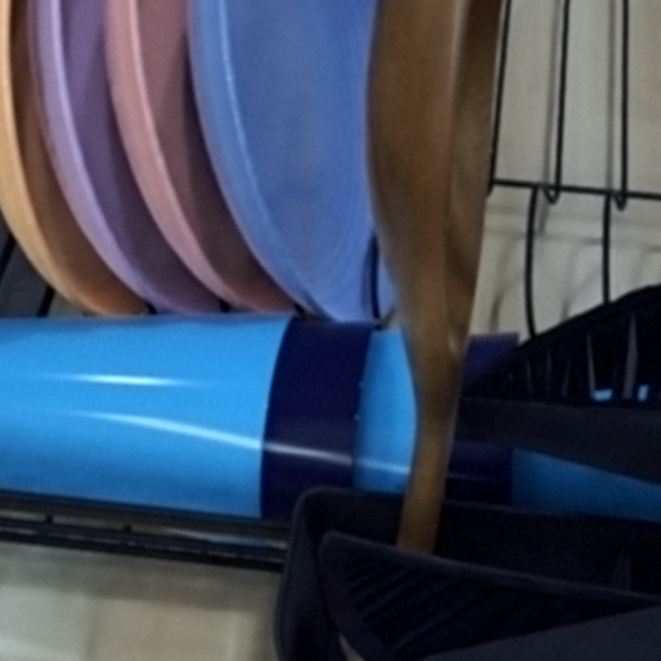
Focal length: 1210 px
How far are pixel 352,469 and pixel 578,574 from each other in cm? Format: JSON Answer: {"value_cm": 6.9}
does pixel 645,3 sit further than 40cm away from the lens
Format: JSON Answer: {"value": true}
How far apart are the brown wooden spoon near 432,24 and pixel 254,603 in real space, point to point in cm? Format: JSON Answer: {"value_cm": 28.2}
From the camera, how far is the brown wooden spoon near 432,24 in cm? Format: JSON Answer: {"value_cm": 16.5}
What's the straight distance from pixel 356,327 over to pixel 92,240 in cm? Format: JSON Answer: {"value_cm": 8.2}
Taking depth into account, what's the distance between pixel 645,3 and pixel 531,530 in cm? Format: JSON Answer: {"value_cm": 36.1}
